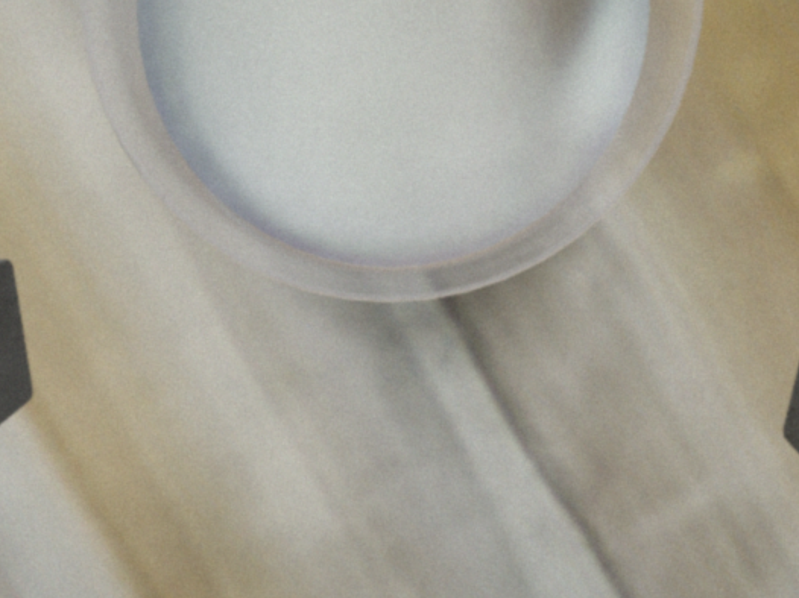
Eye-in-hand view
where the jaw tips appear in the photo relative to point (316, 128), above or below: below
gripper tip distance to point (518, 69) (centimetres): 5.5
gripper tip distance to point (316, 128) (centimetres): 4.7
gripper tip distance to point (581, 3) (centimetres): 6.6
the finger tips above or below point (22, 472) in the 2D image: above
